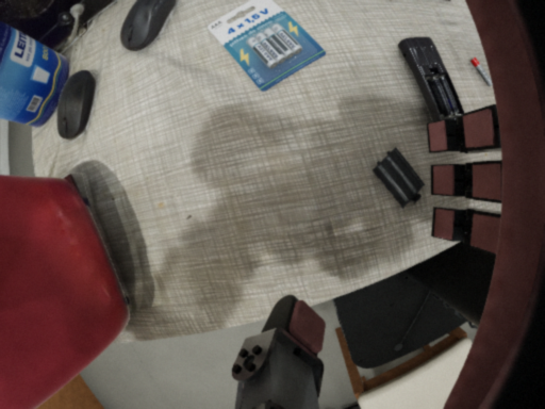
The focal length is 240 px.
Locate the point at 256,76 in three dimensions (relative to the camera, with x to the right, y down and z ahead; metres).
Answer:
(-0.017, -0.135, 0.231)

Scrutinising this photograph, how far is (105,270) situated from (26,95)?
0.276 m

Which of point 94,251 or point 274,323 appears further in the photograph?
point 94,251

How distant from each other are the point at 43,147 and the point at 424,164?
530 millimetres

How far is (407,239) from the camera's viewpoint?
229mm

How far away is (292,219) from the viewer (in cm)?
23.9

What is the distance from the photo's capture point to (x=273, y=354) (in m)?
0.083

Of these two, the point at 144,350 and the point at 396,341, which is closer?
the point at 396,341

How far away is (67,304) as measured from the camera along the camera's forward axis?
14.7 cm

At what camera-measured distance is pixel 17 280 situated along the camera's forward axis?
105 mm

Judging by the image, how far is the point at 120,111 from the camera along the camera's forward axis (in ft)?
0.808

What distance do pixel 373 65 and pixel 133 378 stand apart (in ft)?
6.094

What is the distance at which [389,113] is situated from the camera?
224 millimetres

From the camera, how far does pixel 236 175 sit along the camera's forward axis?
0.790 feet

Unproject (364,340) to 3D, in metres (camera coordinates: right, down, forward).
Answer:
(0.259, 0.381, 0.576)

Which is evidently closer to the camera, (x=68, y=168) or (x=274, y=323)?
(x=274, y=323)

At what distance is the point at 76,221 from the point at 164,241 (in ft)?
0.345

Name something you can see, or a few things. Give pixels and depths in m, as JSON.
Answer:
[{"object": "black computer mouse", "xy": [138, 22], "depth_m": 0.211}]
